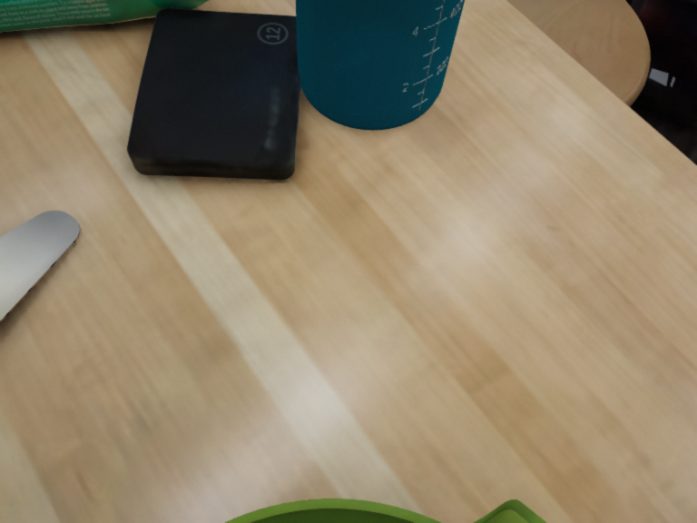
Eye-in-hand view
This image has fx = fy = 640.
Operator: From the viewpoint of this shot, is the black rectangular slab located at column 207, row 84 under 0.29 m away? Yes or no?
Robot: No
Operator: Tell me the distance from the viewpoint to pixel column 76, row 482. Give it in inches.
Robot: 11.4 in
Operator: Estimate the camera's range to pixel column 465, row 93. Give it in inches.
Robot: 16.0 in
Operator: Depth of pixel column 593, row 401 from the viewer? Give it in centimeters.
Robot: 31.8 cm
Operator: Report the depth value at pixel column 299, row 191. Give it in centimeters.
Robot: 36.7 cm
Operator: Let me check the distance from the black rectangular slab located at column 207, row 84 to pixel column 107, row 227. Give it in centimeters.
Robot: 10.1 cm
